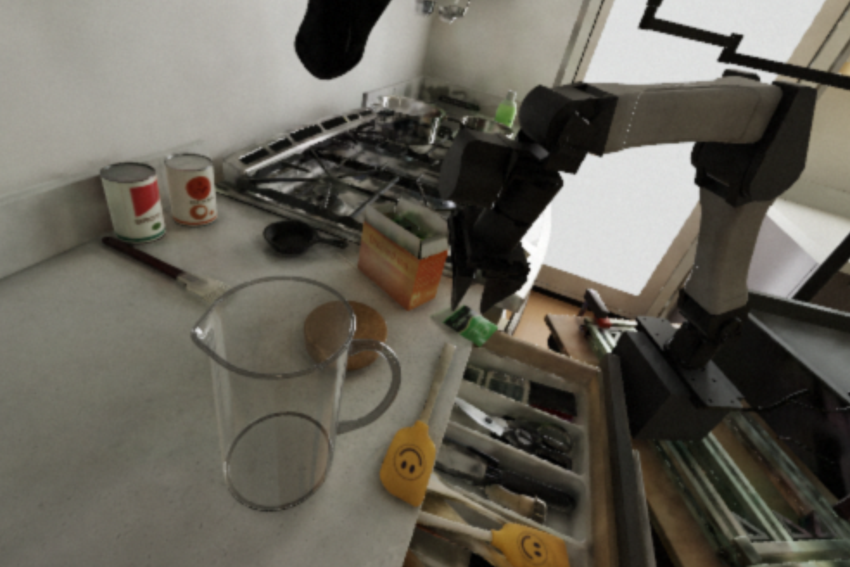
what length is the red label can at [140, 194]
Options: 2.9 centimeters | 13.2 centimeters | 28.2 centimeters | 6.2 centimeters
13.2 centimeters
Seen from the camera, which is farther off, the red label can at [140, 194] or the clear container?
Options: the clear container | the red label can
the red label can
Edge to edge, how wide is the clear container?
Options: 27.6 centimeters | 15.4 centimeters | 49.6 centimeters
15.4 centimeters
